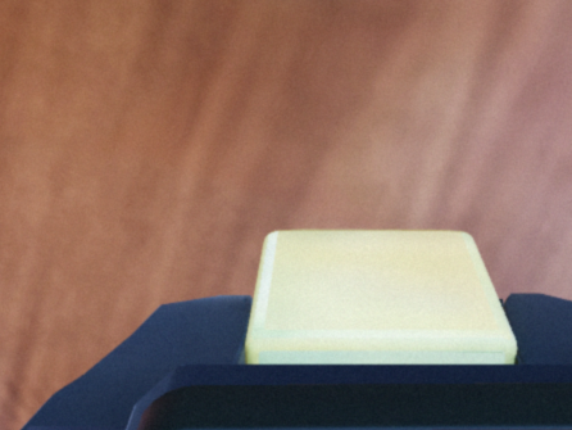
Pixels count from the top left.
<question>Does the gap between the lens and the point at 58,401 exceed 30mm? Reply YES or NO.</question>
<answer>YES</answer>
<question>Camera distance of the point at 116,403?</question>
<answer>About 71mm</answer>
<question>From the camera, how far is the point at 135,358?</question>
<answer>About 81mm</answer>
